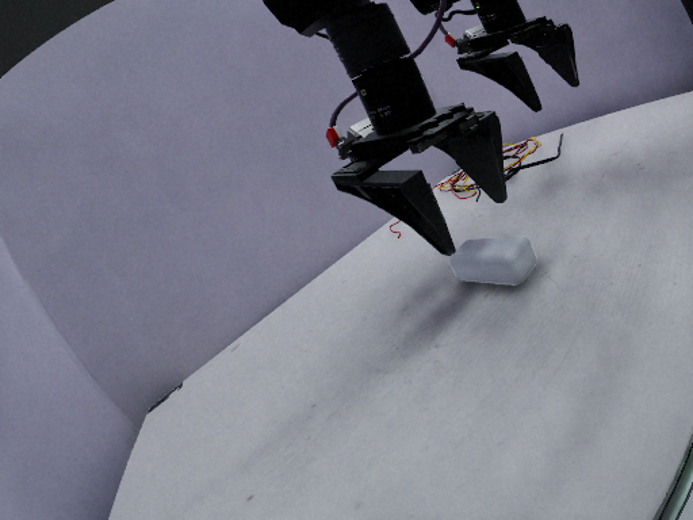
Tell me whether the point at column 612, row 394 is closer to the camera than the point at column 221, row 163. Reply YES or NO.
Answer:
YES
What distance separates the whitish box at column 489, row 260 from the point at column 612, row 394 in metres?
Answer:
0.16
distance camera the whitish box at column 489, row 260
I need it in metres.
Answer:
0.26
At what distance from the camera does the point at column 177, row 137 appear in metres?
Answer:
0.62
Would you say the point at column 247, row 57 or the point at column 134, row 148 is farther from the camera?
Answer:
point at column 247, row 57
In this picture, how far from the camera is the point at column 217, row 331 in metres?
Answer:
0.67
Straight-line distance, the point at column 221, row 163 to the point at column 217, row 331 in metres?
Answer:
0.38
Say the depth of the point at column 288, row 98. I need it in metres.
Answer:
0.73
